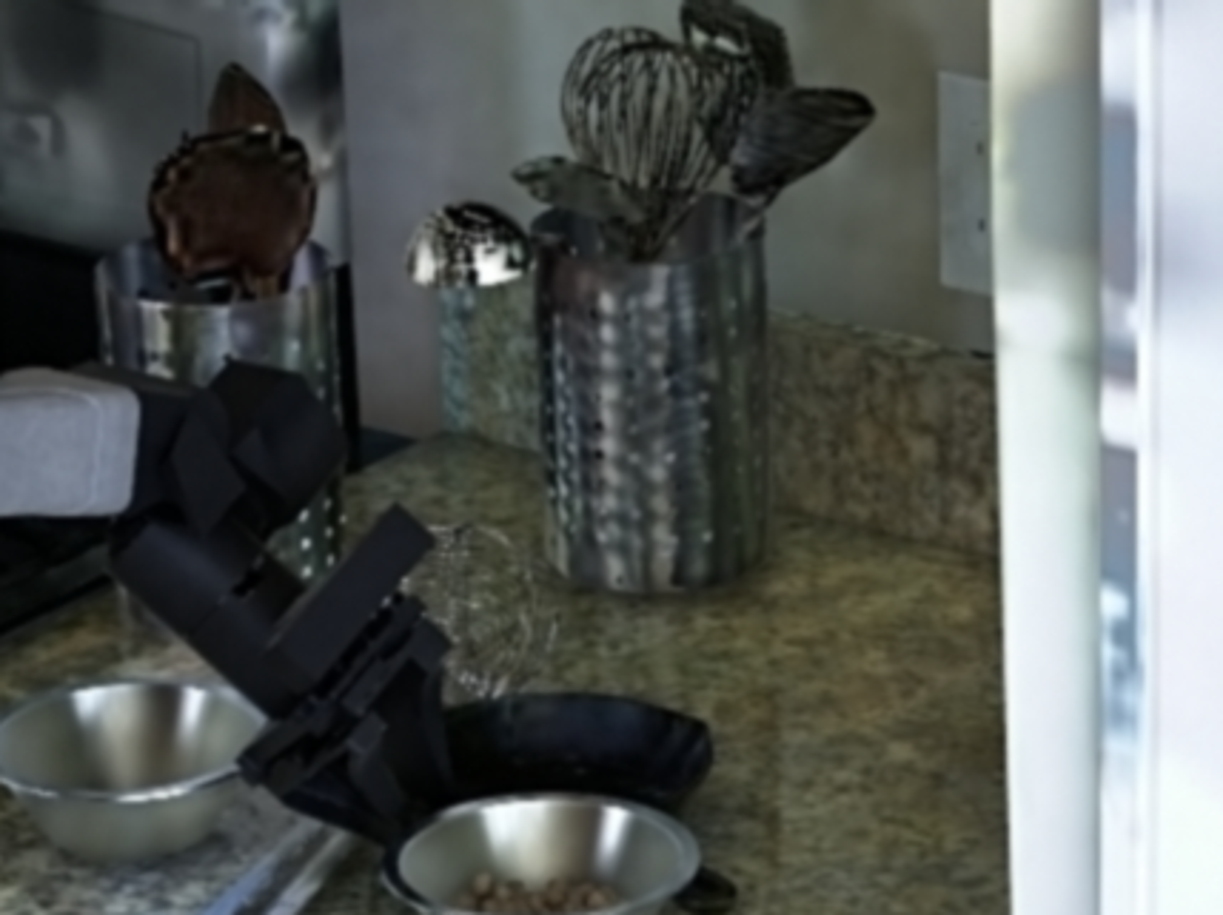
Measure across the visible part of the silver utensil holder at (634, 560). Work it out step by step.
Real size ≈ 11.7 cm
Edge pixels: (539, 397), (769, 388)
Size in pixels = √((769 − 539)² + (397 − 388)²) = 230 px
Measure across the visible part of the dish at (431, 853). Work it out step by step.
Real size ≈ 12.6 cm
Edge pixels: (391, 890), (677, 890)
Size in pixels = 677 − 391 = 286 px
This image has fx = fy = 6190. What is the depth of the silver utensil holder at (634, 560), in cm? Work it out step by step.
Depth = focal length × real size / size in pixels = 6190 × 11.7 / 230 = 314.9 cm
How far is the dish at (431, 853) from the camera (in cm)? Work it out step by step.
Depth = focal length × real size / size in pixels = 6190 × 12.6 / 286 = 272.7 cm
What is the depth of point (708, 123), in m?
3.122
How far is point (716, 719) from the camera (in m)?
2.999
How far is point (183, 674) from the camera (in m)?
3.070
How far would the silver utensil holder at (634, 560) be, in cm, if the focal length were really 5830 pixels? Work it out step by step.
Depth = focal length × real size / size in pixels = 5830 × 11.7 / 230 = 296.6 cm
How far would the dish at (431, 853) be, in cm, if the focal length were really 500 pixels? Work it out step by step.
Depth = focal length × real size / size in pixels = 500 × 12.6 / 286 = 22.0 cm
